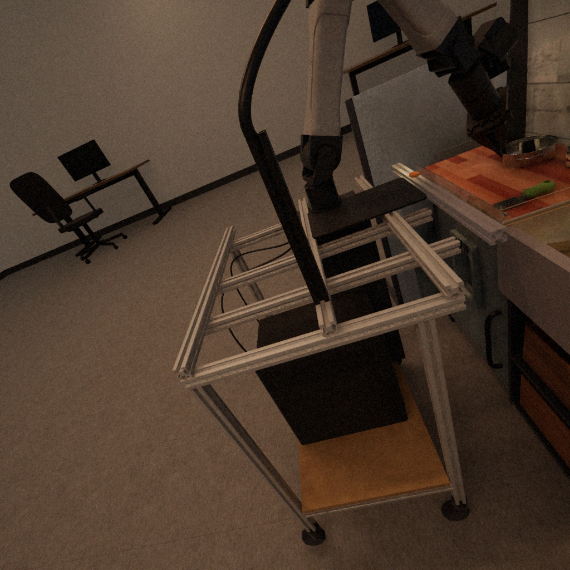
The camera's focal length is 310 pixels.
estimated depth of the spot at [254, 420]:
104 centimetres
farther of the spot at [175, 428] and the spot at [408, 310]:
the spot at [175, 428]
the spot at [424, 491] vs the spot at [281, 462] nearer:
the spot at [424, 491]
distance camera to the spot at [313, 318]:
65 centimetres
